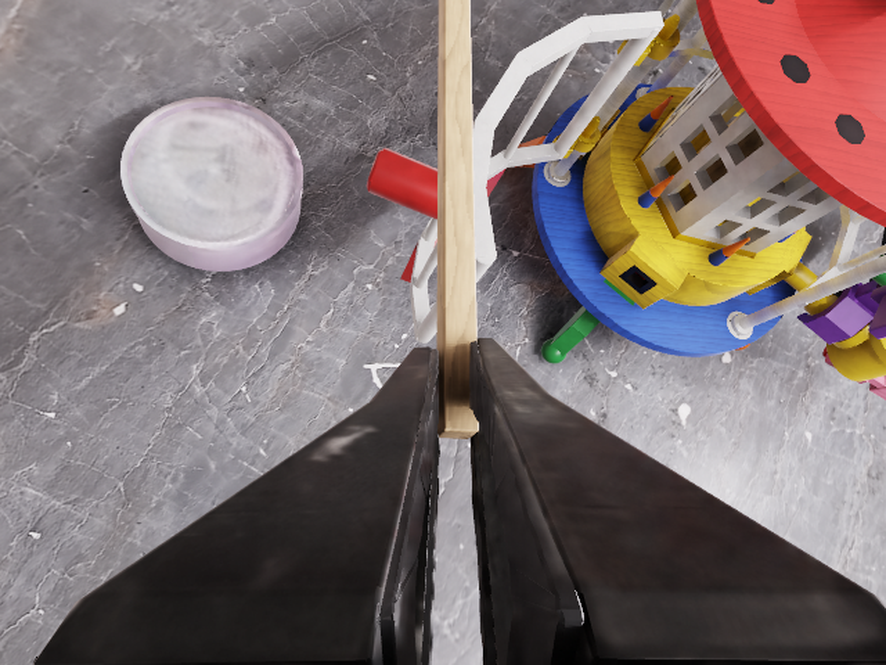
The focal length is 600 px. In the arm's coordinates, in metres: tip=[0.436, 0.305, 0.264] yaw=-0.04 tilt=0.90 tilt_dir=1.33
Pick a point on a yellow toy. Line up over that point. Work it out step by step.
Yellow toy: pixel (622, 211)
Where the gripper would land: (346, 468)
Offset right in the image: about 0.119 m
Offset up in the image: about 0.119 m
Image right, in the arm's axes = (cos(yaw), sin(yaw)) = (cos(-0.04), sin(-0.04)) = (0.999, -0.040)
Image up, in the arm's axes = (-sin(yaw), cos(yaw)) = (0.040, 0.999)
Move = offset right * image right + offset up * image up = 0.119 * (0.999, -0.040) + 0.119 * (0.040, 0.999) = (0.124, 0.114) m
New position = tip + move = (0.436, 0.305) + (0.124, 0.114) = (0.560, 0.419) m
Distance to move = sqrt(0.124^2 + 0.114^2) = 0.168 m
Lined up to begin with (within 0.02 m)? 0.168 >= 0.02, so no
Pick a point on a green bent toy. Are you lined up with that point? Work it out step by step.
Green bent toy: pixel (571, 338)
Where the gripper would land: (346, 468)
Offset right in the image: about 0.118 m
Offset up in the image: about 0.072 m
Image right, in the arm's axes = (cos(yaw), sin(yaw)) = (cos(-0.04), sin(-0.04)) = (0.999, -0.040)
Image up, in the arm's axes = (-sin(yaw), cos(yaw)) = (0.040, 0.999)
Move = offset right * image right + offset up * image up = 0.118 * (0.999, -0.040) + 0.072 * (0.040, 0.999) = (0.121, 0.067) m
New position = tip + move = (0.436, 0.305) + (0.121, 0.067) = (0.557, 0.372) m
Distance to move = sqrt(0.121^2 + 0.067^2) = 0.138 m
Lined up (within 0.02 m)? 0.138 >= 0.02, so no
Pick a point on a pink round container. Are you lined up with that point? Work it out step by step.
Pink round container: pixel (216, 193)
Where the gripper would land: (346, 468)
Offset right in the image: about -0.074 m
Offset up in the image: about 0.131 m
Image right, in the arm's axes = (cos(yaw), sin(yaw)) = (cos(-0.04), sin(-0.04)) = (0.999, -0.040)
Image up, in the arm's axes = (-sin(yaw), cos(yaw)) = (0.040, 0.999)
Move = offset right * image right + offset up * image up = -0.074 * (0.999, -0.040) + 0.131 * (0.040, 0.999) = (-0.069, 0.134) m
New position = tip + move = (0.436, 0.305) + (-0.069, 0.134) = (0.367, 0.439) m
Distance to move = sqrt((-0.069)^2 + 0.134^2) = 0.151 m
Lined up (within 0.02 m)? 0.151 >= 0.02, so no
